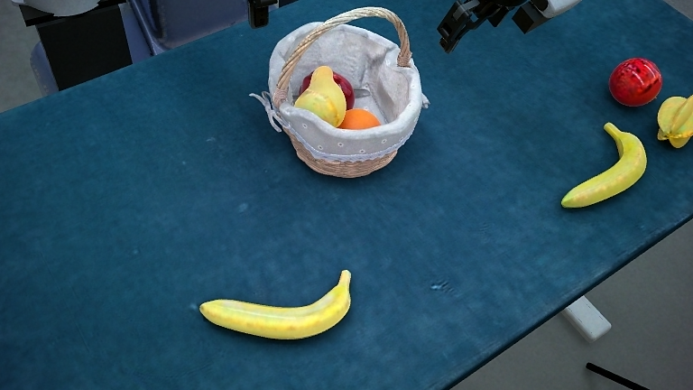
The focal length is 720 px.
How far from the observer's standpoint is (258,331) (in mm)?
873

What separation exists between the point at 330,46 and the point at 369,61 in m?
0.063

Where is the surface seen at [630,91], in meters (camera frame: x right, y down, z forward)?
(0.446, -0.162, 1.136)

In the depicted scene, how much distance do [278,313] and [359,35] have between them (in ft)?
1.434

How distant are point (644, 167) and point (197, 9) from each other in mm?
853

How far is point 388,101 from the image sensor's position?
1074 millimetres

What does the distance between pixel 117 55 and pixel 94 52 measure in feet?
0.144

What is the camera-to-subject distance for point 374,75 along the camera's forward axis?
3.589 ft

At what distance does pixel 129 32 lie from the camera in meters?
1.494

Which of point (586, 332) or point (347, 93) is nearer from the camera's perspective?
point (347, 93)

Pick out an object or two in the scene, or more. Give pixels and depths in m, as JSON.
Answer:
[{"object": "yellow star fruit", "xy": [677, 131], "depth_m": 1.101}, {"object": "basket", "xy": [345, 45], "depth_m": 1.083}, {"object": "yellow banana", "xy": [237, 315], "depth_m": 0.876}]

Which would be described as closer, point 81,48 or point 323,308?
point 323,308

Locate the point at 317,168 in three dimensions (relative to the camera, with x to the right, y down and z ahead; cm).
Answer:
(-4.2, -3.9, 104.7)

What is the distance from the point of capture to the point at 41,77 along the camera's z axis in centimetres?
166.6

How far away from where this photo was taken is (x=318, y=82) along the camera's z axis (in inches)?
39.02

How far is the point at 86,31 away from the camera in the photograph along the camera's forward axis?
126.3 cm

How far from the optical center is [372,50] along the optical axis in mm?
1076

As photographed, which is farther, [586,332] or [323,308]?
[586,332]
